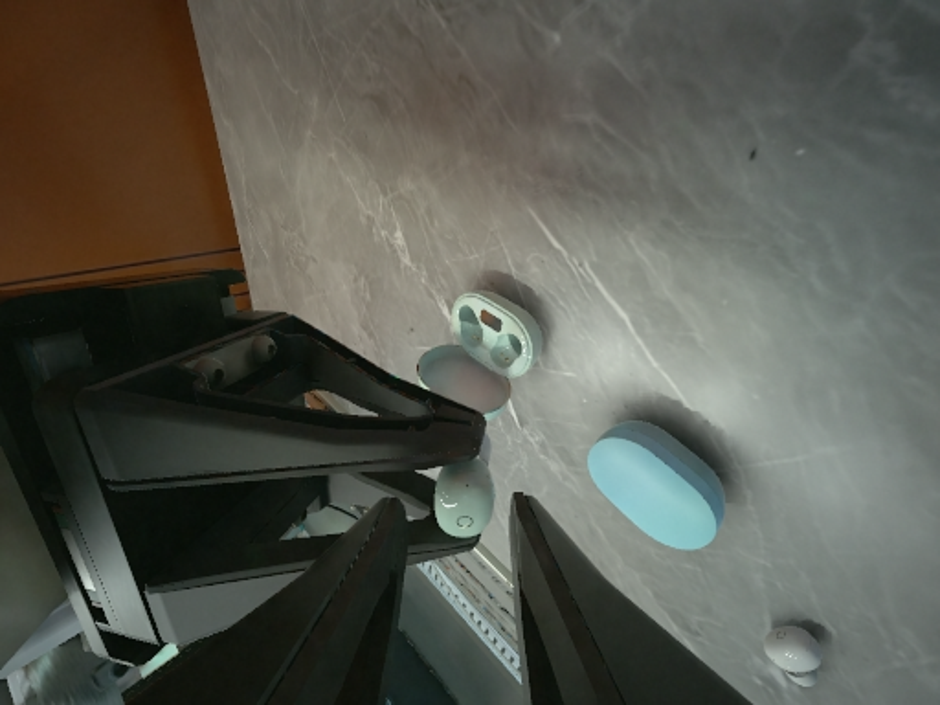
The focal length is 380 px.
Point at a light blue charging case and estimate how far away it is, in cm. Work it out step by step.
Location: (667, 483)
Opposite edges: (629, 517), (690, 450)
Apparent size = sqrt((690 - 629)**2 + (517 - 450)**2) = 91 px
True size ~ 4.2 cm
Depth = focal length * true size / apparent size = 380 * 4.2 / 91 = 17.5 cm
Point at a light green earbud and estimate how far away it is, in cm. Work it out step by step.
Location: (474, 487)
Opposite edges: (435, 484), (493, 484)
Apparent size = 493 - 435 = 58 px
True size ~ 1.4 cm
Depth = focal length * true size / apparent size = 380 * 1.4 / 58 = 9.2 cm
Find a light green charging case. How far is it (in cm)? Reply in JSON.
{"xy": [507, 347], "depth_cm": 21.9}
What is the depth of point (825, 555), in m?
0.15
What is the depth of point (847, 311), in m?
0.12
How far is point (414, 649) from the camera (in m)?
0.58
